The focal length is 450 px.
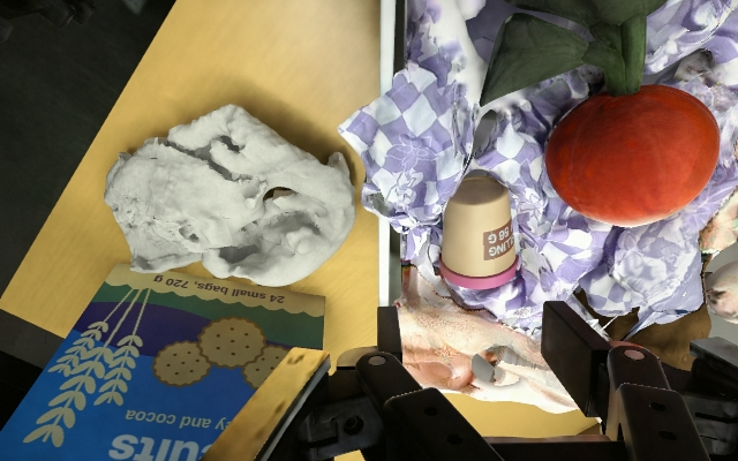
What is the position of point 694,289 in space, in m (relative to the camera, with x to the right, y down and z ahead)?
(0.187, 0.034, 0.261)

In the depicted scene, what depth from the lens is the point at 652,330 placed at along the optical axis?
30.4cm

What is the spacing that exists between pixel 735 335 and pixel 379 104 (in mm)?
349

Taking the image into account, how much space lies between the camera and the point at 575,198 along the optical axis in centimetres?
23.8

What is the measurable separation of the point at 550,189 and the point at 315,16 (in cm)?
22.1

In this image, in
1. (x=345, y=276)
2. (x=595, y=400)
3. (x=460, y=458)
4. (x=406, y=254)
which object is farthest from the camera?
(x=345, y=276)

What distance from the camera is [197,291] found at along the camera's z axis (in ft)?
1.594

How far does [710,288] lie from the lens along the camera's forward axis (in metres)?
0.287

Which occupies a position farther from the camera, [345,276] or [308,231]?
[345,276]

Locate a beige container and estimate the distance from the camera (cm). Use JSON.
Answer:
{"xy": [488, 239], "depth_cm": 26.5}

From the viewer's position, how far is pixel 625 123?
21.2 centimetres

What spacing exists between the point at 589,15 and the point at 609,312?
0.607 feet

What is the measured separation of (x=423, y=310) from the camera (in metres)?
0.303

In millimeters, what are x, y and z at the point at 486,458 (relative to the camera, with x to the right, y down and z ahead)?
(20, 39, 79)

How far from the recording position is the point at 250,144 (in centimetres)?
35.1

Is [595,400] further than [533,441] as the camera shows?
Yes

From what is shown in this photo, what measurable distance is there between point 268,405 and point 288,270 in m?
0.323

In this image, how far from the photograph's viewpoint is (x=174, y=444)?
1.153 ft

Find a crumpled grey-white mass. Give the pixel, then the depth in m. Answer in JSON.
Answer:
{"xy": [167, 217], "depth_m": 0.373}
